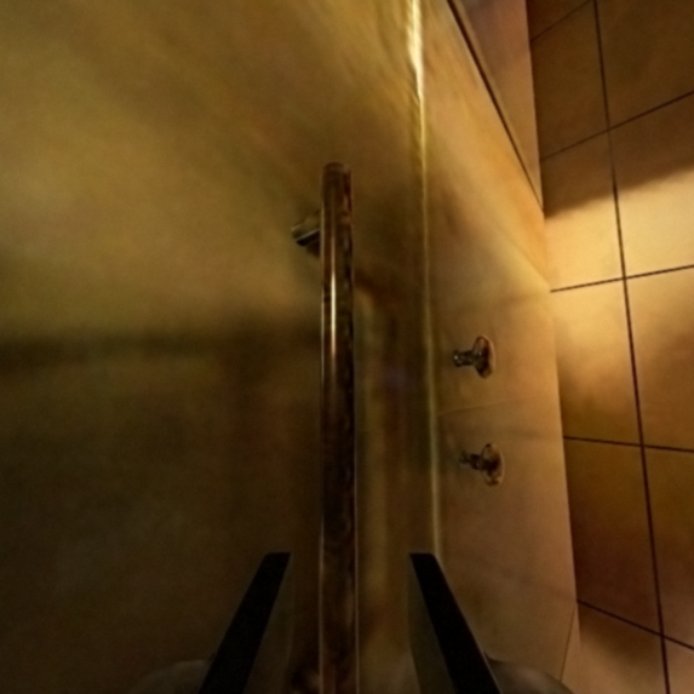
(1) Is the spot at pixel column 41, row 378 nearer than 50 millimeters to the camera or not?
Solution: nope
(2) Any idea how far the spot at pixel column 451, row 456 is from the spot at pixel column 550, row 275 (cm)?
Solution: approx. 72.3 centimeters
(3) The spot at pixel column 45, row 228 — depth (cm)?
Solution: approx. 6.4 centimeters
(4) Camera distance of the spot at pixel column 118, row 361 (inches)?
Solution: approx. 2.8 inches
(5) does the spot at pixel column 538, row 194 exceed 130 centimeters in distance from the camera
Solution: nope
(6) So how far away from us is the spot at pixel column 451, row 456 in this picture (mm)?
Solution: approx. 203 millimeters
